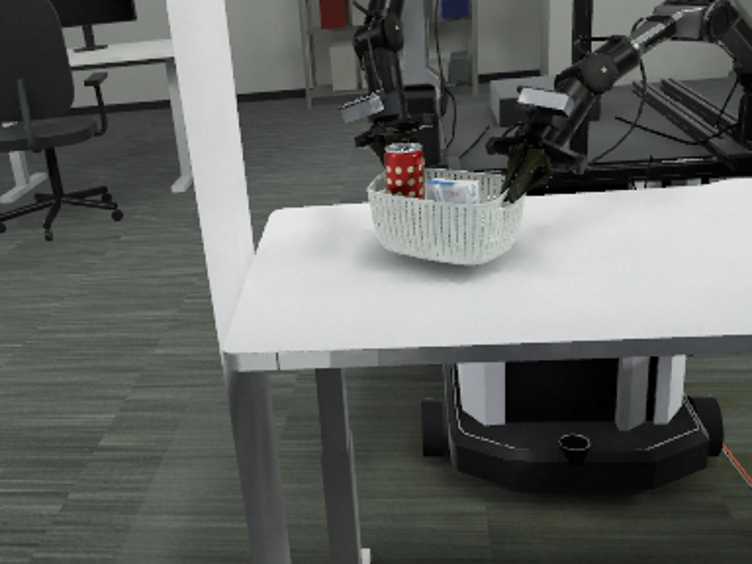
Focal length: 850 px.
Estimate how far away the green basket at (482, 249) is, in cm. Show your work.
True size ≈ 21.5 cm
Edges: (370, 209), (520, 222)
Size in the image = √((520 - 370)² + (222 - 209)²) = 151 px
Depth = focal length × true size / size in the image = 850 × 21.5 / 151 = 121.0 cm
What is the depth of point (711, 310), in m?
1.043
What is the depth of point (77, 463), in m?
2.247
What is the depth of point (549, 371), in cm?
188.1
